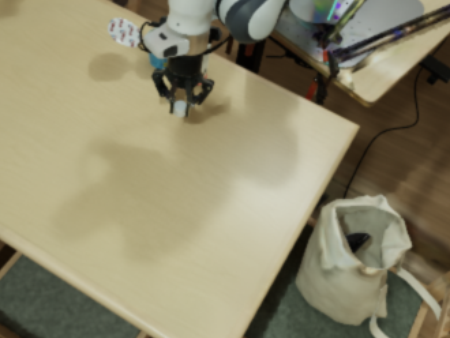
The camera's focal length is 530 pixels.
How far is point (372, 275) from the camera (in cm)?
127.8
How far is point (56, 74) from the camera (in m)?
1.425
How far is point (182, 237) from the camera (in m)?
1.210
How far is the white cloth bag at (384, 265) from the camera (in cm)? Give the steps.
Physical size ≈ 30.9 cm
Edges: (351, 324), (406, 227)
Size in the image = sqrt((406 - 351)^2 + (324 - 227)^2) = 112 px
Distance from the camera = focal length * physical size / size in the image = 530 * 30.9 / 112 = 146.2 cm
